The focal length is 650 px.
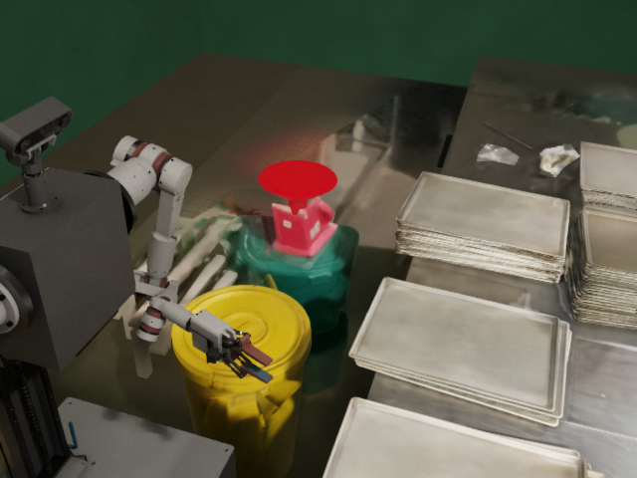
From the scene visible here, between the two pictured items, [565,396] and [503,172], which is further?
[503,172]

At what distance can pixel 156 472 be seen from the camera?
1784 mm

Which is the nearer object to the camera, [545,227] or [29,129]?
[29,129]

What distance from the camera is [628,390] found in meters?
1.47

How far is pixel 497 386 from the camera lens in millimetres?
1444

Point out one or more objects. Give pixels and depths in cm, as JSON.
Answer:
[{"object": "silver baking tray", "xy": [443, 324], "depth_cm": 161.5}, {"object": "red disc", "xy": [294, 186], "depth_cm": 250.8}, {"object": "crumpled paper", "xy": [553, 165], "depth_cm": 235.5}]

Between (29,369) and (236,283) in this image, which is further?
(236,283)

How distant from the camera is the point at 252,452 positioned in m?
2.05

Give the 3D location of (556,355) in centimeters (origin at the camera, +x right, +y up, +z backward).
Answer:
(56.0, -27.2, -152.7)

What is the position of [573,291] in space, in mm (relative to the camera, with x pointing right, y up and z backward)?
(654, -134, -1665)

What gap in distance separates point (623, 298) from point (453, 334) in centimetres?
43.4

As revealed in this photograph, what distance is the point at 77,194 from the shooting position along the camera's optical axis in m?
1.24

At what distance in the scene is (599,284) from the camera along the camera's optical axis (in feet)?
5.27

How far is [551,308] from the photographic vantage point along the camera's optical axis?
171.2 cm

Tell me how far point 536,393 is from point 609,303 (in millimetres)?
364

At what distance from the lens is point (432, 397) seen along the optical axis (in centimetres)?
143.7

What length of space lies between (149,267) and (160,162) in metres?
0.33

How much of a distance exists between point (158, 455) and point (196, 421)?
0.23 m
